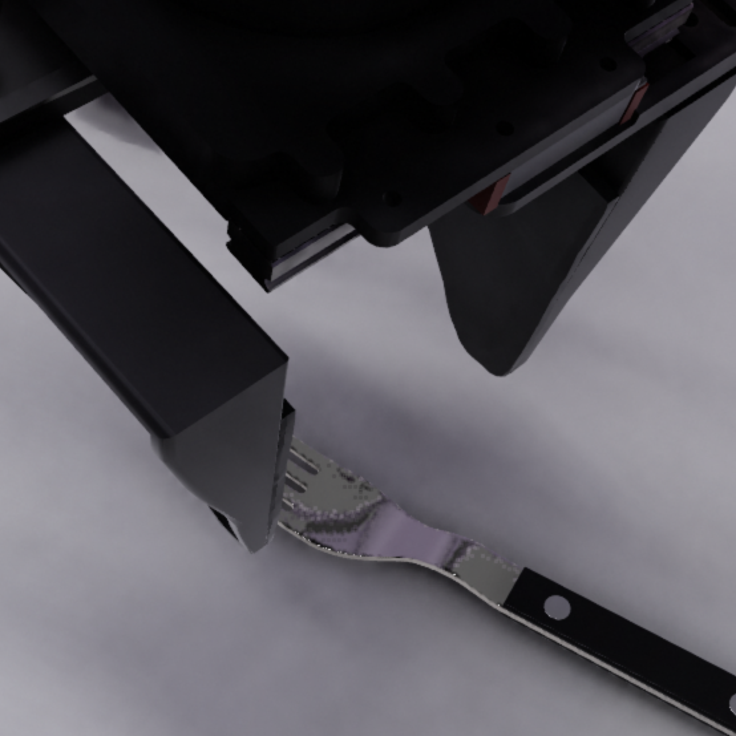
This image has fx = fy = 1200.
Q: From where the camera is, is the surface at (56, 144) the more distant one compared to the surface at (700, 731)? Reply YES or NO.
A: NO
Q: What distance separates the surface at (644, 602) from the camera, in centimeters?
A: ~29.7 centimeters
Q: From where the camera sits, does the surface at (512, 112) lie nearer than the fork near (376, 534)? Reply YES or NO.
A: YES
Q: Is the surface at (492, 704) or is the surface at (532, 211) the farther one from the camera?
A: the surface at (492, 704)
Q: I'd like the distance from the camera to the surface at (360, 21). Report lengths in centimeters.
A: ~15.6 centimeters
